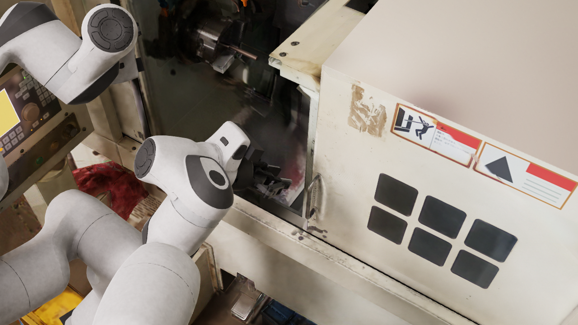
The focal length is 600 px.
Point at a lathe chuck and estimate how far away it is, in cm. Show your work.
Location: (213, 31)
Opposite edges: (214, 69), (229, 16)
Size in the image = √((229 - 214)² + (69 - 16)²) = 55 px
Actual size ≈ 15.5 cm
Depth = focal length · actual size / size in the image = 600 · 15.5 / 55 = 169.1 cm
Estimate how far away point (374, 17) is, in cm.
110.8
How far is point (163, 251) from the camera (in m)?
0.762
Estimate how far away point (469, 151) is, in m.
0.975
